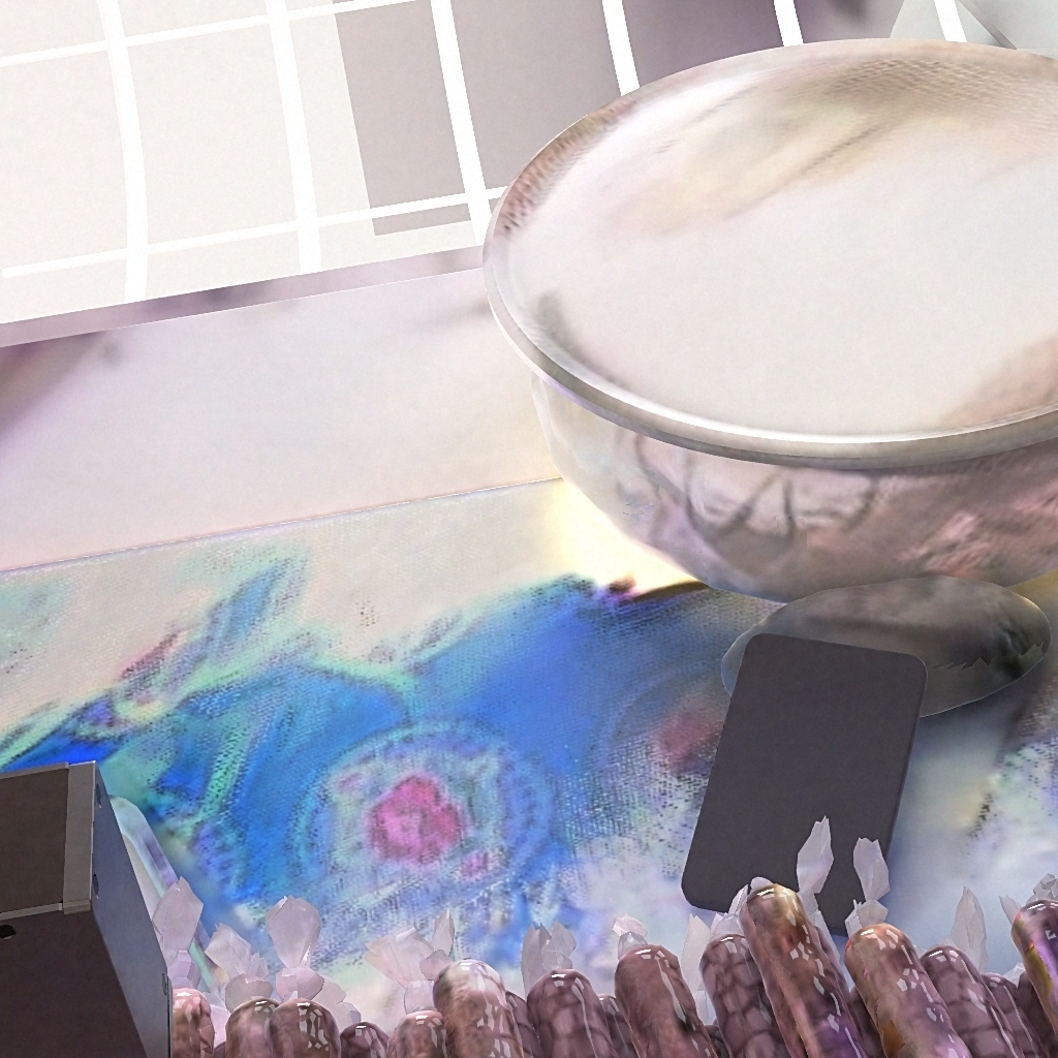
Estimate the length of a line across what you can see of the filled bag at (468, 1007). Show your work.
Actual span: about 2.0 cm
Edge pixels: (443, 1017), (505, 994)
Span in pixels = sqrt((505 - 443)^2 + (1017 - 994)^2) = 66 px
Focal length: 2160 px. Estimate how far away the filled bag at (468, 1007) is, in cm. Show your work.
Depth = focal length * actual span / span in pixels = 2160 * 2.0 / 66 = 65.5 cm
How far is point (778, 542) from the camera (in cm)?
88.7
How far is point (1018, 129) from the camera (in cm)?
97.2
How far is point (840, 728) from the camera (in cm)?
81.4
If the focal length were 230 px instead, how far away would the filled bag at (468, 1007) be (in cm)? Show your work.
Depth = focal length * actual span / span in pixels = 230 * 2.0 / 66 = 7.0 cm
